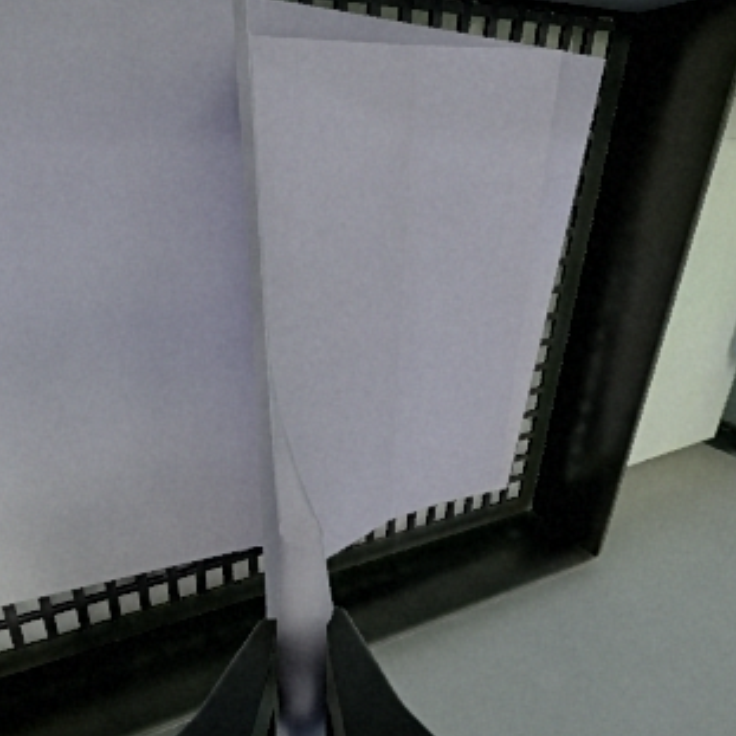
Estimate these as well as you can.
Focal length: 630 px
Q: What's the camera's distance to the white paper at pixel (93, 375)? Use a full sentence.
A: From the look of it, the white paper at pixel (93, 375) is 9.0 inches from the camera.
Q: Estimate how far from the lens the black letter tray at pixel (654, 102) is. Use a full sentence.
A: From where the picture was taken, the black letter tray at pixel (654, 102) is about 12.2 inches away.
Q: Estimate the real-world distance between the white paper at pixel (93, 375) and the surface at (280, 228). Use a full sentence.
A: The direct distance between the white paper at pixel (93, 375) and the surface at (280, 228) works out to 3.4 inches.
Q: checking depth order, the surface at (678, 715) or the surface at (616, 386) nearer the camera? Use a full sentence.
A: Of the surface at (678, 715) and the surface at (616, 386), the camera is closer to the surface at (678, 715).
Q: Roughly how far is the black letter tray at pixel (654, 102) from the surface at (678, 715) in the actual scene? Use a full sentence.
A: The distance from the black letter tray at pixel (654, 102) to the surface at (678, 715) is 10.6 inches.
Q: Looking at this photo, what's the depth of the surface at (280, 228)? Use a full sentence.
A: From the look of it, the surface at (280, 228) is 9.1 inches from the camera.
